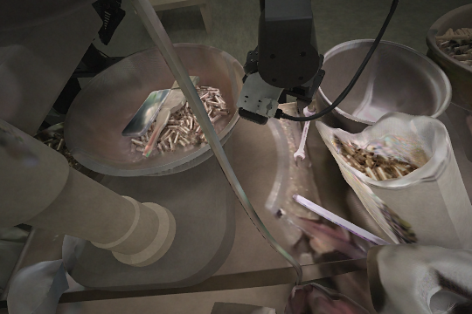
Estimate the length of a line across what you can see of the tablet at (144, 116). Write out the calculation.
Real size ≈ 14.3 cm
Opposite edges: (130, 136), (165, 89)
Size in pixels = sqrt((165 - 130)^2 + (136 - 89)^2) = 59 px
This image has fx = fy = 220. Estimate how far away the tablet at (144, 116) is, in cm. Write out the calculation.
Distance = focal length * real size / size in pixels = 220 * 14.3 / 59 = 53.3 cm
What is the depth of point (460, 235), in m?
0.30
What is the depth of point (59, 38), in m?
0.23
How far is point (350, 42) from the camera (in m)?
0.47
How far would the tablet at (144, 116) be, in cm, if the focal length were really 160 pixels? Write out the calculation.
Distance = focal length * real size / size in pixels = 160 * 14.3 / 59 = 38.8 cm
